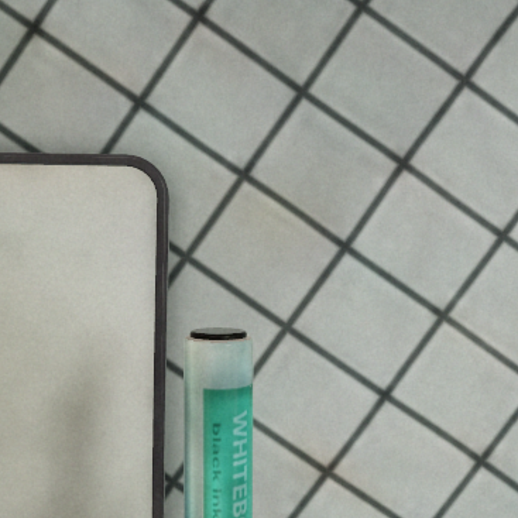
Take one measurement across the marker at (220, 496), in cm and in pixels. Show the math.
True span: about 1.5 cm
Edges: (183, 496), (252, 496)
Span in the image = 252 - 183 = 69 px
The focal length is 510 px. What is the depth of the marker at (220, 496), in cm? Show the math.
Distance = focal length * true span / span in the image = 510 * 1.5 / 69 = 11.1 cm
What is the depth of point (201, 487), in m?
0.106
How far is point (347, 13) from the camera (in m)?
0.190
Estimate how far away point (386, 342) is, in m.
0.198
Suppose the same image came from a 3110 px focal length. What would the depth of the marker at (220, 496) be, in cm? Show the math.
Distance = focal length * true span / span in the image = 3110 * 1.5 / 69 = 67.6 cm
